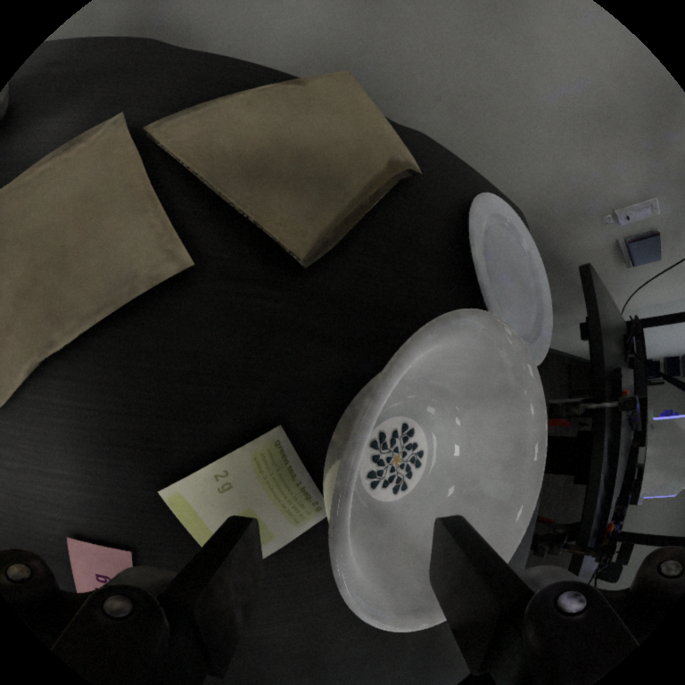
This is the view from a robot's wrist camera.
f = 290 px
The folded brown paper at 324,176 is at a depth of 138 mm.
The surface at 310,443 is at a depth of 137 mm.
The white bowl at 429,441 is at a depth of 167 mm.
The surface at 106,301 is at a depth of 90 mm.
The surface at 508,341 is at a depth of 125 mm.
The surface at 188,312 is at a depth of 115 mm.
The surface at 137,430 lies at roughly 97 mm from the camera.
